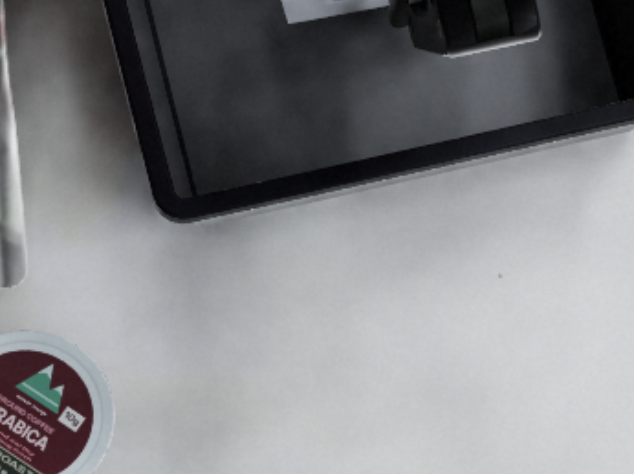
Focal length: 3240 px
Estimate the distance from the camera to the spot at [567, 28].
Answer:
1010 mm or so.
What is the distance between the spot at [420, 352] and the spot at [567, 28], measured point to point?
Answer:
Straight line: 115 mm.
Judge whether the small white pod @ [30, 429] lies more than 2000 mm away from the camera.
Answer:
no
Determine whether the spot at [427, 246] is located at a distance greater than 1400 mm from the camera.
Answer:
no
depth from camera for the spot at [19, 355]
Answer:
That's 923 mm.
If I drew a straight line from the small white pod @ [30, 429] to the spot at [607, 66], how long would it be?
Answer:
Estimated: 221 mm.
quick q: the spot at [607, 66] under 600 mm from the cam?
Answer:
no
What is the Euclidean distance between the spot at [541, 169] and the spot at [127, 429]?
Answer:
Straight line: 151 mm.
